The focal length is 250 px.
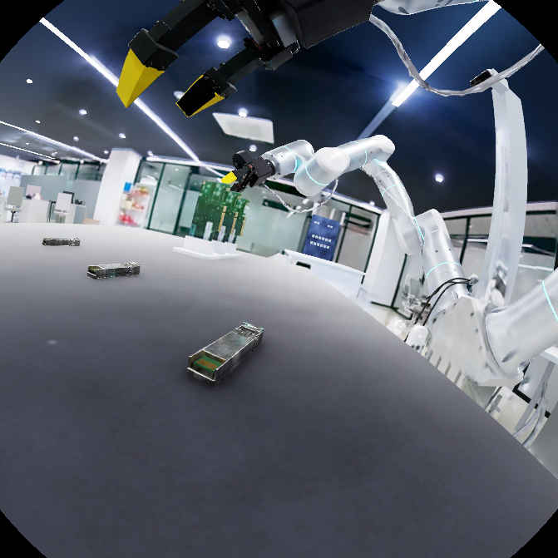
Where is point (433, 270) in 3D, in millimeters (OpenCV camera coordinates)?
(443, -27, 610)

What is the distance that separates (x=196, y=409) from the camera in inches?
2.82

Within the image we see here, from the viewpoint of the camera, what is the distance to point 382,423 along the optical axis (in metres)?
0.085

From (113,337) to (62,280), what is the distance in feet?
0.314

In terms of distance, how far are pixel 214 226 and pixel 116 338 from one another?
15.30 inches

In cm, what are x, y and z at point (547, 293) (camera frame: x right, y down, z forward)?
(47.9, 2.1, 24.9)

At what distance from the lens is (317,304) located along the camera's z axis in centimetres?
29.8

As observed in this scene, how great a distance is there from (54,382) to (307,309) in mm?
231

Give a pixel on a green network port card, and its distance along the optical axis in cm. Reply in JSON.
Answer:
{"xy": [209, 219], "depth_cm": 45.9}

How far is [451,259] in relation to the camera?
587 mm

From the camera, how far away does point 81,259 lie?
8.04 inches

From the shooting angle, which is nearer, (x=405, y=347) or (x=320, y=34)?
(x=320, y=34)

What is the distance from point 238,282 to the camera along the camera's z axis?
30.9 cm

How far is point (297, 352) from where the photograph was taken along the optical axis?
14.3cm

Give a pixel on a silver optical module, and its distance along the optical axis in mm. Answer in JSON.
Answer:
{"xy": [126, 269], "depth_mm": 196}

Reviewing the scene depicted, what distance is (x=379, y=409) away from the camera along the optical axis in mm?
96

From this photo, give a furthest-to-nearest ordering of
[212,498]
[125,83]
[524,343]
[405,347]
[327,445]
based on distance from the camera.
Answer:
[524,343] > [405,347] > [125,83] > [327,445] > [212,498]

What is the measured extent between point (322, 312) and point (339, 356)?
0.114 meters

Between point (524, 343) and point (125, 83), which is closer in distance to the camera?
point (125, 83)
